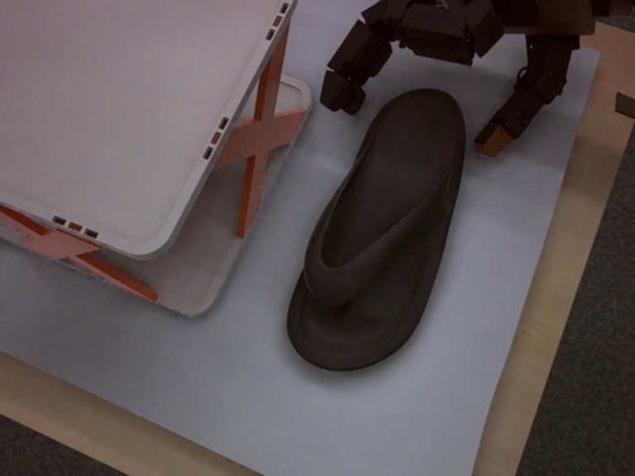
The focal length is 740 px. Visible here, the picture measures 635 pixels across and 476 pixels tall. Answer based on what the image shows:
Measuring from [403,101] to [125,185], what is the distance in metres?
0.30

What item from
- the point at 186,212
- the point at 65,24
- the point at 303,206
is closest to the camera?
the point at 186,212

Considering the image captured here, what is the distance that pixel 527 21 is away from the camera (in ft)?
2.07

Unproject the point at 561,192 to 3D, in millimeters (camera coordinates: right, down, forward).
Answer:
(236, -44, 716)

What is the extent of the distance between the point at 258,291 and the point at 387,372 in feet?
0.45

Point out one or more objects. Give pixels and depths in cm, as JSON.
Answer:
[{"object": "black flip flop", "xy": [362, 261], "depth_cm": 61.7}]

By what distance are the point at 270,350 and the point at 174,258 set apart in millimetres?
125

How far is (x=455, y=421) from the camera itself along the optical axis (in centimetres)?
62.8

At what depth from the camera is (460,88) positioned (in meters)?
0.74

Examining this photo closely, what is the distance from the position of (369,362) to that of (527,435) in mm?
152

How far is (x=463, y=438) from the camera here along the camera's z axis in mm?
623

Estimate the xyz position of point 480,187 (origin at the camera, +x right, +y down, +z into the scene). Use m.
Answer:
(0.155, -0.048, 0.702)

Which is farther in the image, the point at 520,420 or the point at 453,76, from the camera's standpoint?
the point at 453,76

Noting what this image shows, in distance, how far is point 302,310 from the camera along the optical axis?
0.65 metres

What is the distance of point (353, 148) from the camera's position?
72.4 centimetres

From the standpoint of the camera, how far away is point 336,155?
723mm

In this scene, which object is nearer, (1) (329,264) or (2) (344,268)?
(2) (344,268)

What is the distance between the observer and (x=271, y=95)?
614mm
